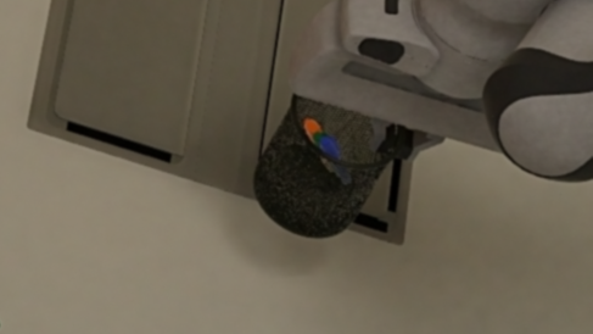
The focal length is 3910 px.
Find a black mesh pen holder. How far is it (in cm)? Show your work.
Location: (290, 184)
Endpoints: (271, 140), (372, 191)
Apparent span = √((372 - 271)² + (191 - 140)²) = 113 px
True span ≈ 8.4 cm
Distance = focal length × true span / apparent span = 3910 × 8.4 / 113 = 290.7 cm
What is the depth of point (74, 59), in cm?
306.5
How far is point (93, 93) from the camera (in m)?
3.05
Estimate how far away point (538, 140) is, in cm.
264.4
